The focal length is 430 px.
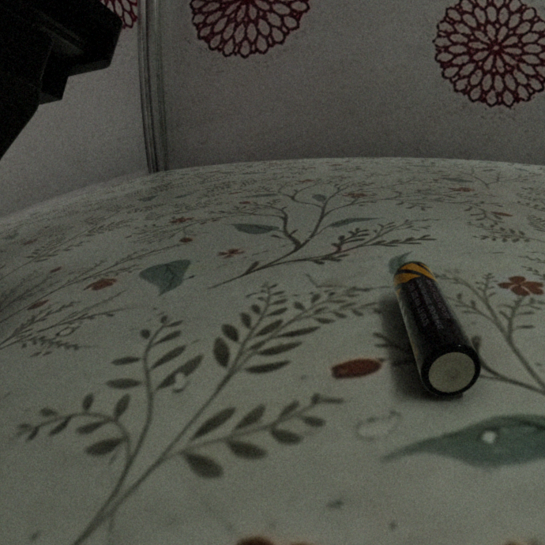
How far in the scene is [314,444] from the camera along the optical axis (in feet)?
0.197

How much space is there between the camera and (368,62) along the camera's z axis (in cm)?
55.4

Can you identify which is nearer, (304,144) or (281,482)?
(281,482)

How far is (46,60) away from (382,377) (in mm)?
98

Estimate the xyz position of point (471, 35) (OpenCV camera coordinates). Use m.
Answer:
(0.250, -0.335, 0.484)

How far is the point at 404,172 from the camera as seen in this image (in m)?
0.364

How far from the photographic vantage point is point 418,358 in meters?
0.067

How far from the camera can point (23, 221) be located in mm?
377

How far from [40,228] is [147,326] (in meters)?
0.253

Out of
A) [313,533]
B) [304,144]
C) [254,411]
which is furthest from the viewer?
[304,144]

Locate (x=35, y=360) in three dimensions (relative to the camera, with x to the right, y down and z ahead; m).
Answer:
(-0.061, 0.020, 0.098)

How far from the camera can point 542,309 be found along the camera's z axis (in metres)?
0.091

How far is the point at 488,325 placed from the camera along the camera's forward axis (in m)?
0.087

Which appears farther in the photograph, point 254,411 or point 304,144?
point 304,144

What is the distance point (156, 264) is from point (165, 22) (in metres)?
0.662

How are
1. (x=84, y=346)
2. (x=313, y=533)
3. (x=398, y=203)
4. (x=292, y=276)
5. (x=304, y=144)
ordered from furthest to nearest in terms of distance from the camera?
(x=304, y=144)
(x=398, y=203)
(x=292, y=276)
(x=84, y=346)
(x=313, y=533)

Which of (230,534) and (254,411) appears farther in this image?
(254,411)

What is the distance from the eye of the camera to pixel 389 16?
20.46 inches

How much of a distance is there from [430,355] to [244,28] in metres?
0.676

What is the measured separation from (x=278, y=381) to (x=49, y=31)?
0.097 meters

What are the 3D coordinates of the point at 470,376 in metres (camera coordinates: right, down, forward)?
(0.032, 0.017, 0.062)

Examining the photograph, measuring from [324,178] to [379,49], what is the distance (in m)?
0.325

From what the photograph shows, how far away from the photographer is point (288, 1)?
0.566 meters
